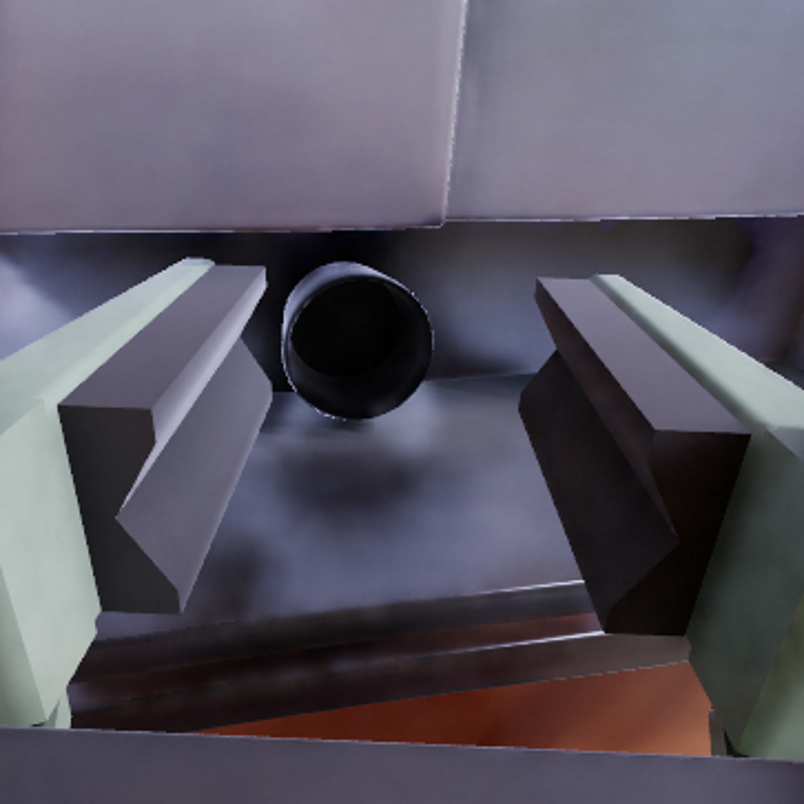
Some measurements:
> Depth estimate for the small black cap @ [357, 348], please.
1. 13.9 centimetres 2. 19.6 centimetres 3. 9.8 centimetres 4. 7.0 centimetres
1
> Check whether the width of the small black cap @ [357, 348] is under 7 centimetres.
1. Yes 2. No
1
